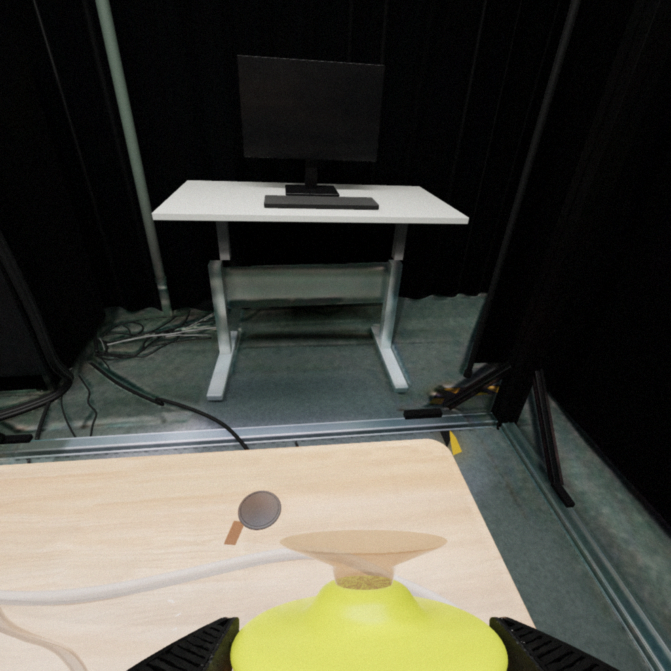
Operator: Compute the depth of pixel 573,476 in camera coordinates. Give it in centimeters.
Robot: About 132.4 cm.
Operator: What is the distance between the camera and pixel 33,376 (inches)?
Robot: About 58.4 in.
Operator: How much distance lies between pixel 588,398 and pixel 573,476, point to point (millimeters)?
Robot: About 303 mm.
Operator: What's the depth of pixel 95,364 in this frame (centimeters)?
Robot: About 170.3 cm.
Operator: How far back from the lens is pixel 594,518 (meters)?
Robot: About 1.191 m.
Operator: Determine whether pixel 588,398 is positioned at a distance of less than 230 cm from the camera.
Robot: Yes.
